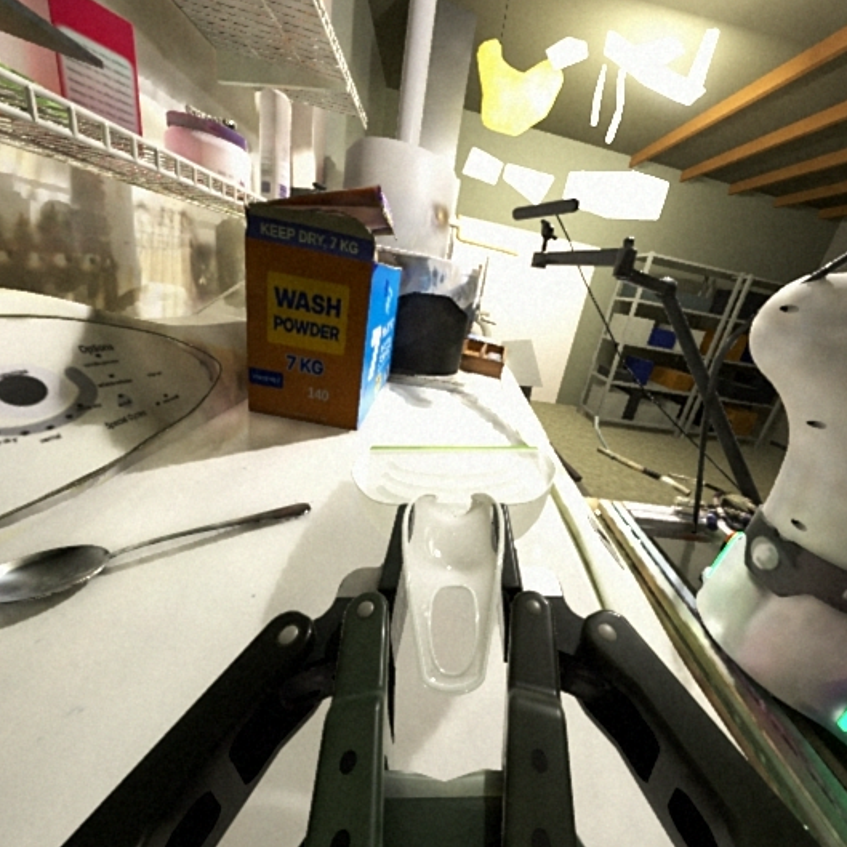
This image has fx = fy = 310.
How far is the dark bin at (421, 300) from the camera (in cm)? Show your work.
Physical size ≈ 27.0 cm
Edges: (428, 256), (428, 375)
Size in pixels = 375 - 256 = 119 px
Depth = focal length * physical size / size in pixels = 310 * 27.0 / 119 = 70.3 cm
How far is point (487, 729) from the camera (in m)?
0.174
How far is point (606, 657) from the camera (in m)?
0.076
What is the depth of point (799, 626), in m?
0.291
